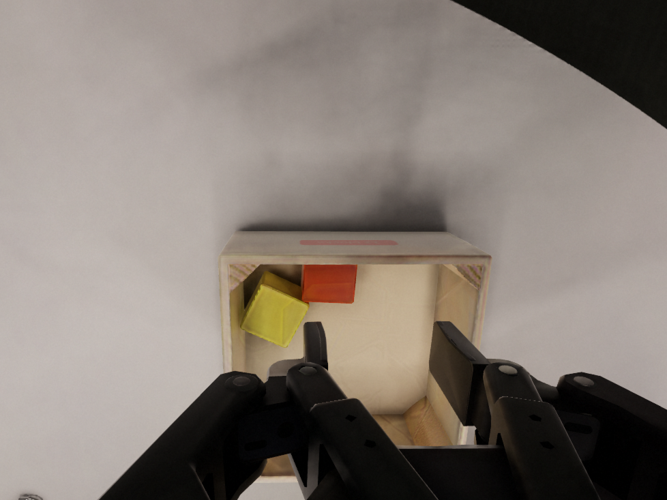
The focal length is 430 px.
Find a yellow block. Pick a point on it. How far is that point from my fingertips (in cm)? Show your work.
Where the fingertips would meet: at (375, 342), depth ≈ 16.8 cm
Yellow block: at (265, 314), depth ≈ 24.0 cm
Ahead = object depth - fingertip depth = 24.0 - 16.8 = 7.2 cm
Right of the fingertips ≈ -4.9 cm
Down from the fingertips ≈ -0.4 cm
Distance = √(ahead² + right² + down²) = √(7.2² + (-4.9)² + (-0.4)²) = 8.7 cm
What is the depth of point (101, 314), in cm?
27.2
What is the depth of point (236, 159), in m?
0.246
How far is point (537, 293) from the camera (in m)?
0.275
